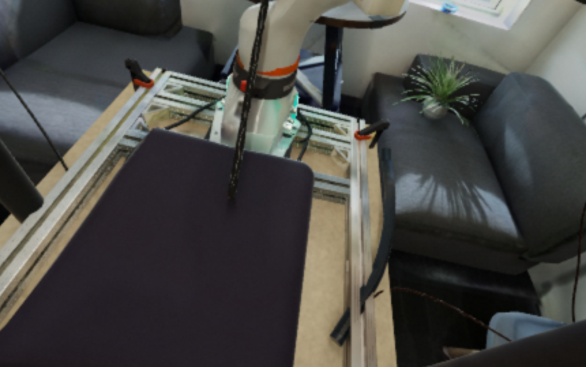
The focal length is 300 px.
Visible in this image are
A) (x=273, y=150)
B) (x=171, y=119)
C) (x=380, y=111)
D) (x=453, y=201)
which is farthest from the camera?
(x=380, y=111)

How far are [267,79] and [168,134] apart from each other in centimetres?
18.8

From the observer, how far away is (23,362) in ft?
0.99

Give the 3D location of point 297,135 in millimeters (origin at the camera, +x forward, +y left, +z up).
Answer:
(655, -18, 115)

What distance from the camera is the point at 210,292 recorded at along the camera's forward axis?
0.36m

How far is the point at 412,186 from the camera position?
4.459 ft

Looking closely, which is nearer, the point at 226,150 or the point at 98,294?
the point at 98,294

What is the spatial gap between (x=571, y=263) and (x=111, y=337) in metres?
1.94

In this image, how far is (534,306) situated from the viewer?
1.58 m

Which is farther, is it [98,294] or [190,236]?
[190,236]

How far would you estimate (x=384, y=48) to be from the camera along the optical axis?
1.87 metres

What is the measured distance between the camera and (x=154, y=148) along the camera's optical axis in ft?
1.50

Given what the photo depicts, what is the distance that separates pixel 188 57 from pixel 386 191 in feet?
4.93

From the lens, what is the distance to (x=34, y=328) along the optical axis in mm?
316

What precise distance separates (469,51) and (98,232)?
2210mm

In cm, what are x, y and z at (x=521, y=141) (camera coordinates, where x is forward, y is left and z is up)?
(138.4, -114.9, 22.7)

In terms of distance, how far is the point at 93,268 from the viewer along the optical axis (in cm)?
35.2
